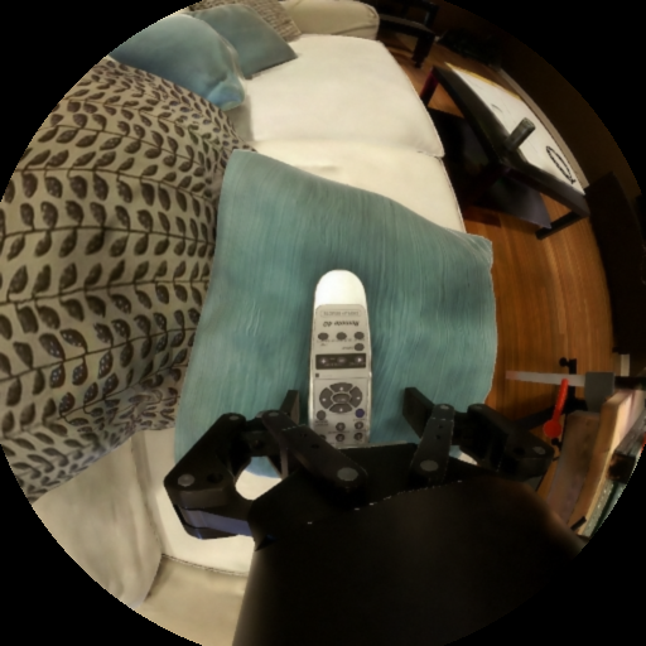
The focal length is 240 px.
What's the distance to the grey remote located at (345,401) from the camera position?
6.2 in
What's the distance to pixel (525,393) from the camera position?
33.3 in
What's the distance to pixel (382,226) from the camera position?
7.0 in
